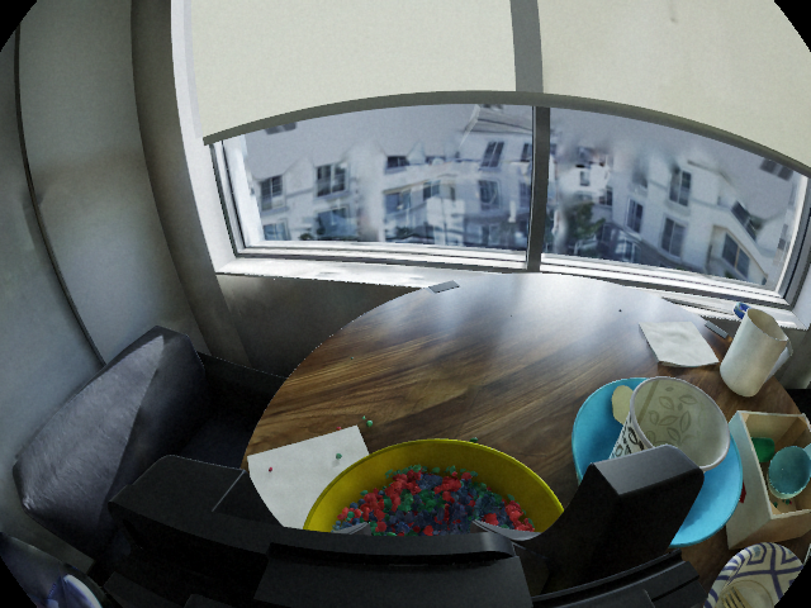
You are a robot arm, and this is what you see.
gripper advance needed to reach the point at x=646, y=405 ... 8.6 cm
the point at x=646, y=405 L/R of the jaws ... right
the point at x=434, y=389 offset from gripper (L/R) ... 1.9 cm right
